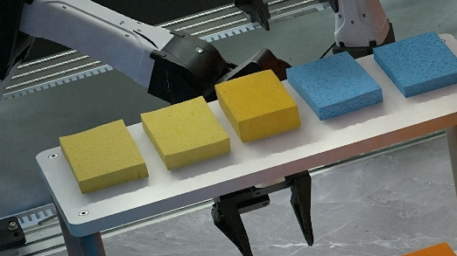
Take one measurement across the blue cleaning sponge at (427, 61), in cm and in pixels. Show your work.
Actual span: about 8.0 cm
Edges: (386, 74), (454, 54)
Apparent span = sqrt((454 - 386)^2 + (74 - 54)^2) = 71 px
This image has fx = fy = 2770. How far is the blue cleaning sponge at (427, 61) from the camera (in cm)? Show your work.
Distance from the camera = focal length * actual span / apparent span = 2770 * 8.0 / 71 = 312.1 cm
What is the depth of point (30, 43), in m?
3.415
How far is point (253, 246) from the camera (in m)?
3.548
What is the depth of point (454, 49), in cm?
315.0
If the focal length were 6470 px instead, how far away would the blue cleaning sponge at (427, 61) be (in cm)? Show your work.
Distance from the camera = focal length * actual span / apparent span = 6470 * 8.0 / 71 = 729.0 cm
